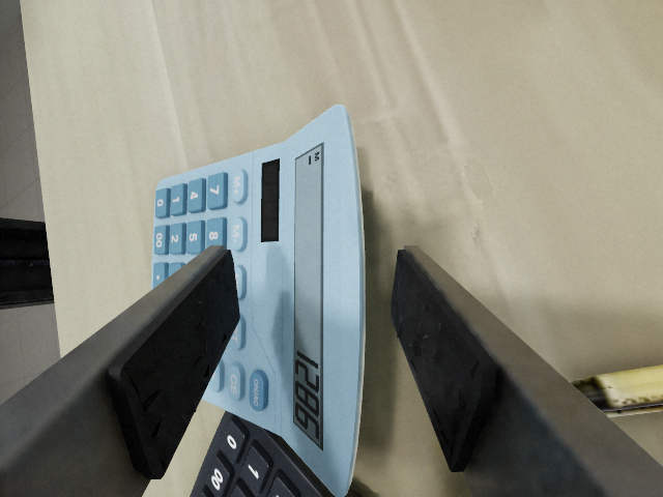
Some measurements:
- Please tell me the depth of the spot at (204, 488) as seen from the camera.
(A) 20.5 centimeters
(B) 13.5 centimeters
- B
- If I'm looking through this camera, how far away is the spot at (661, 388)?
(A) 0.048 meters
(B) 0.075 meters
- B
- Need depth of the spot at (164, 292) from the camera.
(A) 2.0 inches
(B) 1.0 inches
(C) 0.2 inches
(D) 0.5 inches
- A
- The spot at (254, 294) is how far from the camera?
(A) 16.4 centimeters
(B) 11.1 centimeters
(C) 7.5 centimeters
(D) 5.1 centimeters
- B
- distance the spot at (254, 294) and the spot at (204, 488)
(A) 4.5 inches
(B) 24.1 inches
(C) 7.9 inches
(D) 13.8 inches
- A
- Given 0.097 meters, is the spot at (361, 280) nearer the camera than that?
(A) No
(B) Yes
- B
